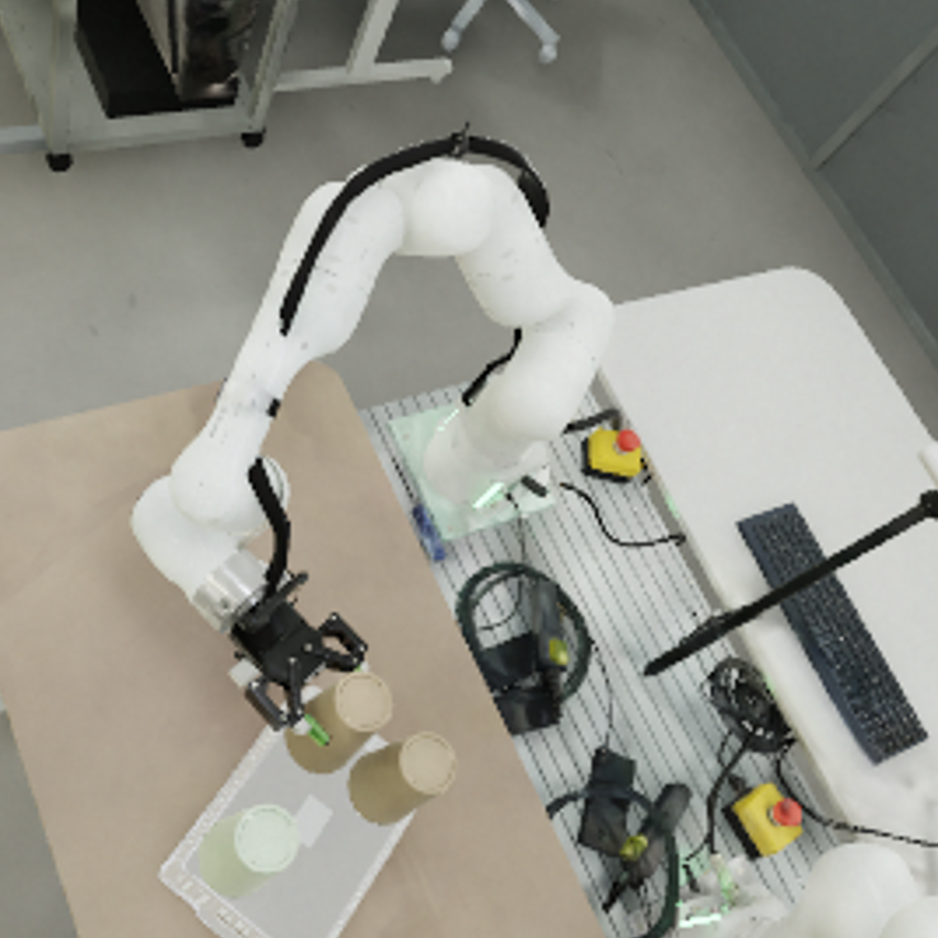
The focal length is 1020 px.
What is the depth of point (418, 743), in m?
1.095
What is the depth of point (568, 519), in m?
1.750
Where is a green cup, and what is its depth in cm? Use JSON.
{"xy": [222, 859], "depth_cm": 104.3}
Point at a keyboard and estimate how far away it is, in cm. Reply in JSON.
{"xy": [817, 631], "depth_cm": 168.2}
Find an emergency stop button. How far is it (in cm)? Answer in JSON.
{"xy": [754, 810], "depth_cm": 153.8}
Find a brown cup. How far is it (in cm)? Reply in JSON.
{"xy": [341, 715], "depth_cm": 106.5}
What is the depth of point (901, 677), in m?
1.723
